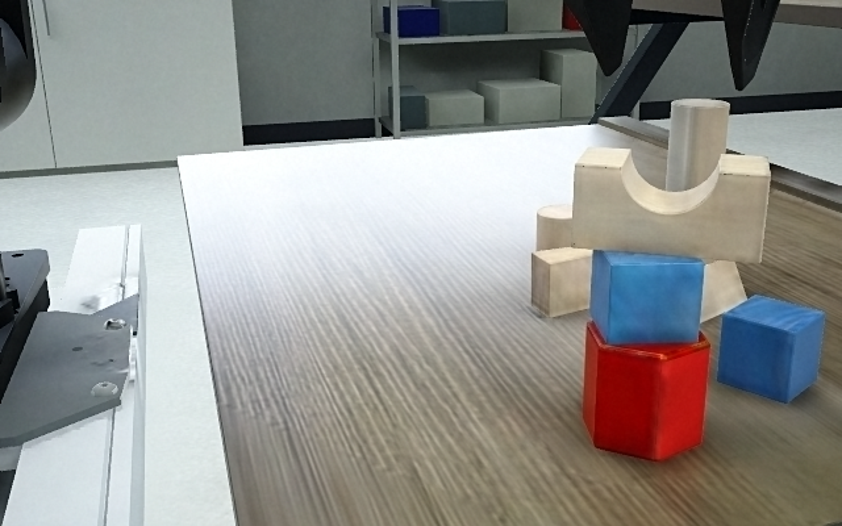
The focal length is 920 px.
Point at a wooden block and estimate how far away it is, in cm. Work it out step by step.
Pixel: (736, 229)
Endpoints: (573, 199), (766, 209)
Size in pixels = sqrt((766 - 573)^2 + (209 - 199)^2) = 193 px
True size: about 6.1 cm
Depth = focal length * true size / size in pixels = 920 * 6.1 / 193 = 29.1 cm
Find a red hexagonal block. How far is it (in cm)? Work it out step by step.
Pixel: (617, 393)
Endpoints: (582, 386), (706, 398)
Size in pixels = sqrt((706 - 582)^2 + (398 - 386)^2) = 125 px
True size: about 4.3 cm
Depth = focal length * true size / size in pixels = 920 * 4.3 / 125 = 31.6 cm
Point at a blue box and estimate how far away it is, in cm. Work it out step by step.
Pixel: (640, 309)
Endpoints: (590, 296), (700, 304)
Size in pixels = sqrt((700 - 590)^2 + (304 - 296)^2) = 110 px
True size: about 3.9 cm
Depth = focal length * true size / size in pixels = 920 * 3.9 / 110 = 32.6 cm
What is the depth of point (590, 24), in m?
0.460
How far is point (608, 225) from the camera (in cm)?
30.6
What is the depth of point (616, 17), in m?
0.470
